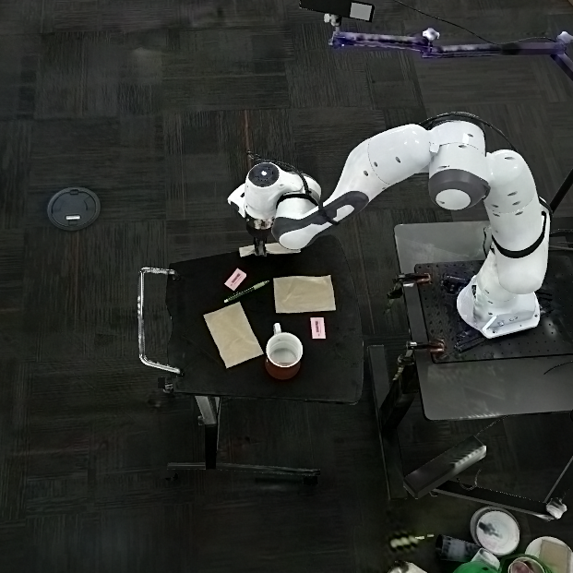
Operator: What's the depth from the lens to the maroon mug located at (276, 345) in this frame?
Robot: 1.94m.
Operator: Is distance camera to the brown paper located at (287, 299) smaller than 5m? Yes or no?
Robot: Yes.
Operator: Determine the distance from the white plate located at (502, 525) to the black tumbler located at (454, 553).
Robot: 0.24m.
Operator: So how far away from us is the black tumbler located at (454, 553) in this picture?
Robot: 2.64m.
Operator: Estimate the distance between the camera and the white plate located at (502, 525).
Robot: 2.76m.
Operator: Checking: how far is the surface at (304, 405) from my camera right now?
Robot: 2.94m.
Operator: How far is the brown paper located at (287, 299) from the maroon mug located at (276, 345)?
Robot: 0.16m.
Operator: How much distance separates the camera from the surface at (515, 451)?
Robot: 2.90m.
